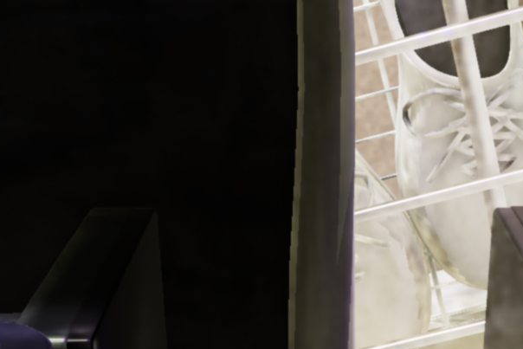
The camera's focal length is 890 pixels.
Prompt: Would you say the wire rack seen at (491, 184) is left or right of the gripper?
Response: right

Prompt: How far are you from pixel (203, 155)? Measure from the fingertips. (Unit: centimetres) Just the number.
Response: 3.1

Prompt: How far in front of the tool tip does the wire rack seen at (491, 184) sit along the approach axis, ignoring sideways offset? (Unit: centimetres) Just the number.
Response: 6.0

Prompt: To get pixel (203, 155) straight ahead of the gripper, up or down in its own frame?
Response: up

